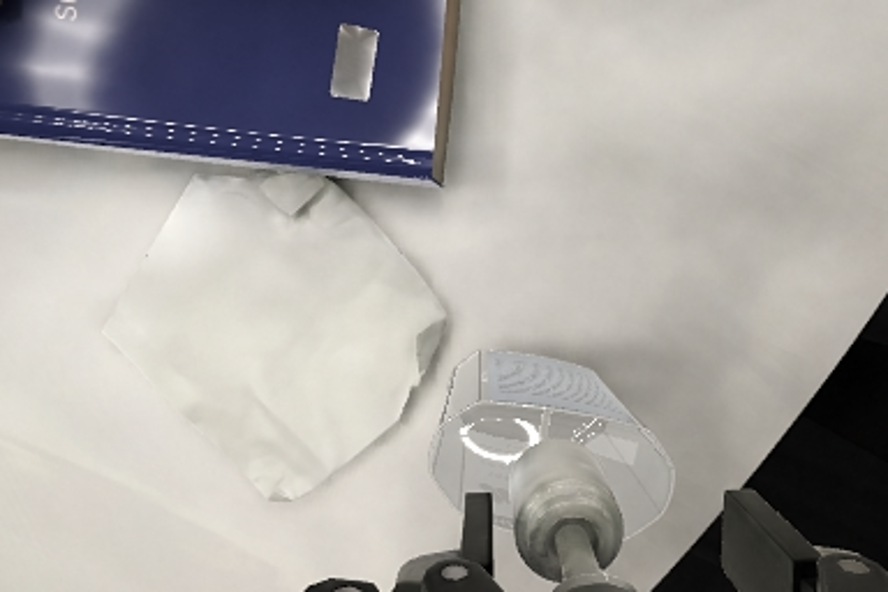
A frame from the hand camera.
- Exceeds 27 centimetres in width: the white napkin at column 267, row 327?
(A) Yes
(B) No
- B
